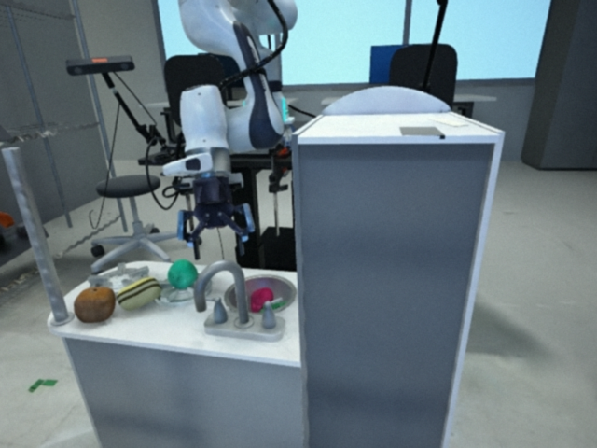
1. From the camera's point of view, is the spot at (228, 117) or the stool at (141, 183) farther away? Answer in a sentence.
Of the stool at (141, 183) and the spot at (228, 117), the one with the larger depth is the stool at (141, 183).
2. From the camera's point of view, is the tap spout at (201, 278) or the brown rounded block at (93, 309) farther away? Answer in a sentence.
Of the brown rounded block at (93, 309) and the tap spout at (201, 278), the one with the larger depth is the brown rounded block.
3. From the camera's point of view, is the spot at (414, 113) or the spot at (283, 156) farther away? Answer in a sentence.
Of the spot at (283, 156) and the spot at (414, 113), the one with the larger depth is the spot at (283, 156).
